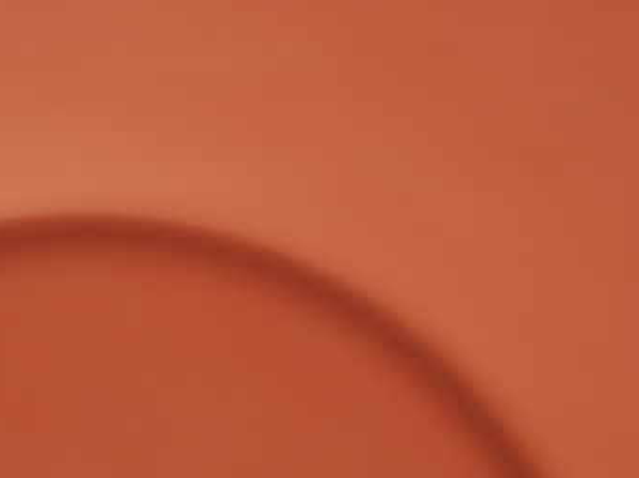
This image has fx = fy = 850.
* **depth of pixel 494,46:** 0.116 m.
* **pixel 547,25 camera distance:** 0.111 m.
* **spatial distance pixel 547,25 to pixel 494,46:** 0.007 m.
* **closest to lens, pixel 622,89 or pixel 413,322:** Pixel 622,89.
* **camera range to pixel 261,170:** 0.146 m.
* **viewer distance to pixel 91,431:** 0.143 m.
* **pixel 49,430 depth (from camera):** 0.141 m.
